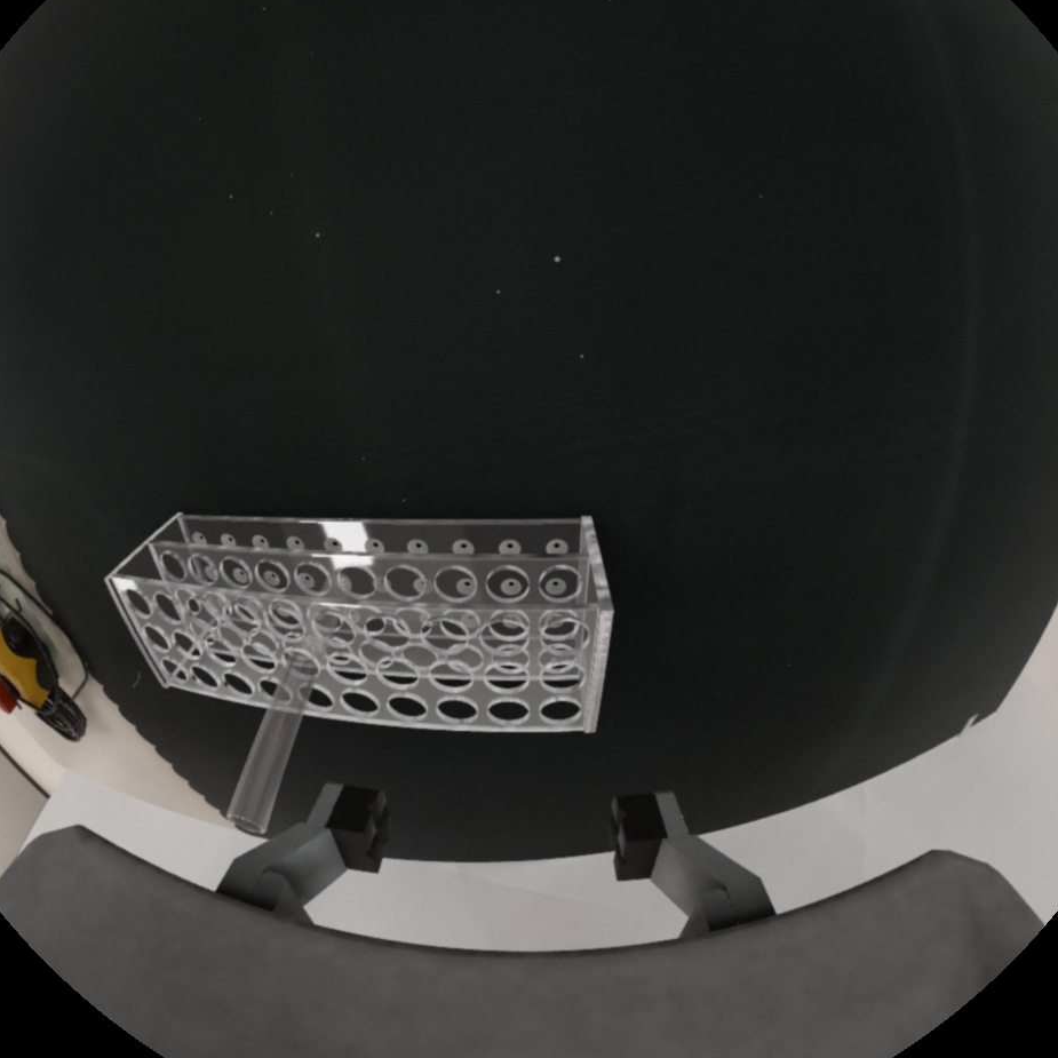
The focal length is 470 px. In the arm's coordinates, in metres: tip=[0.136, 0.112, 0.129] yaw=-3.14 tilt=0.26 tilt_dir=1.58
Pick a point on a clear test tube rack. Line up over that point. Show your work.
Clear test tube rack: pixel (545, 618)
Spot straight below the gripper: (507, 613)
Error right in the image ≈ 0.014 m
Error up in the image ≈ -0.002 m
Image right, in the arm's axes = (cos(yaw), sin(yaw)) = (cos(-3.14), sin(-3.14)) = (-1.000, -0.002)
Image up, in the arm's axes = (-sin(yaw), cos(yaw)) = (0.002, -1.000)
Move = error right × image right + error up × image up = 0.014 × (-1.000, -0.002) + (-0.002) × (0.002, -1.000) = (-0.014, 0.002) m
New position = tip + move = (0.136, 0.112) + (-0.014, 0.002) = (0.122, 0.114) m
Length of the move = √((-0.014)² + 0.002²) = 0.014 m
Already lined up (within 0.02 m)? 0.014 < 0.02, so yes
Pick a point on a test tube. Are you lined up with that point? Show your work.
Test tube: pixel (255, 785)
Spot straight below the gripper: (507, 613)
Error right in the image ≈ -0.093 m
Error up in the image ≈ -0.038 m
Image right, in the arm's axes = (cos(yaw), sin(yaw)) = (cos(-3.14), sin(-3.14)) = (-1.000, -0.002)
Image up, in the arm's axes = (-sin(yaw), cos(yaw)) = (0.002, -1.000)
Move = error right × image right + error up × image up = -0.093 × (-1.000, -0.002) + (-0.038) × (0.002, -1.000) = (0.093, 0.038) m
New position = tip + move = (0.136, 0.112) + (0.093, 0.038) = (0.229, 0.150) m
Length of the move = √(0.093² + 0.038²) = 0.100 m
Lined up (within 0.02 m)? 0.100 ≥ 0.02, so no
